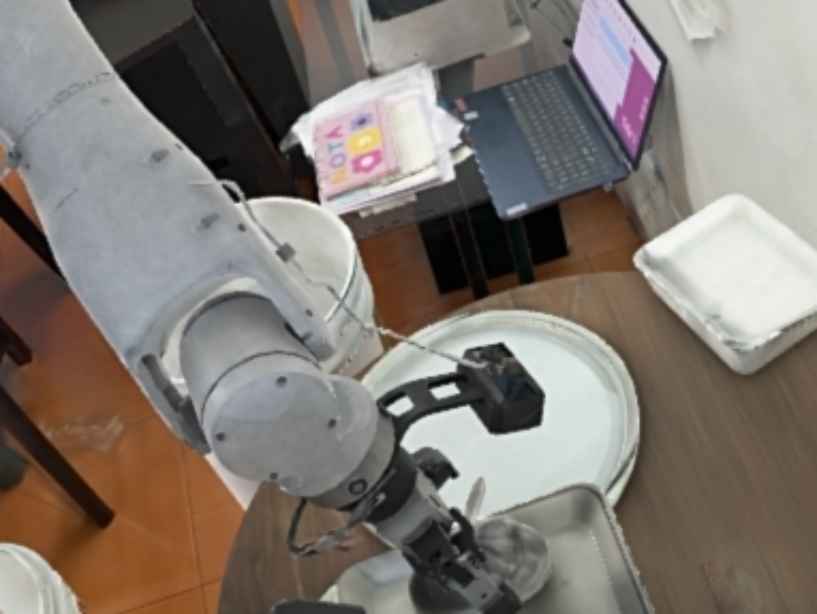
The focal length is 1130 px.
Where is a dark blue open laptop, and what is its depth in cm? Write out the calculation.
Location: (557, 155)
Endpoints: (489, 190), (647, 32)
Size in pixels = sqrt((647 - 489)^2 + (190 - 32)^2) = 223 px
Actual size ≈ 37.7 cm
Depth = focal length * actual size / size in pixels = 1130 * 37.7 / 223 = 191.0 cm
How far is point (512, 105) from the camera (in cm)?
202.6
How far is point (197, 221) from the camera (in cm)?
59.6
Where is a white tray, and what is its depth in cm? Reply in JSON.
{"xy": [762, 302], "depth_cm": 115.3}
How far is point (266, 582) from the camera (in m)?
1.07
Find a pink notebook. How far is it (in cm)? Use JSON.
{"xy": [338, 140], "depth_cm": 195.5}
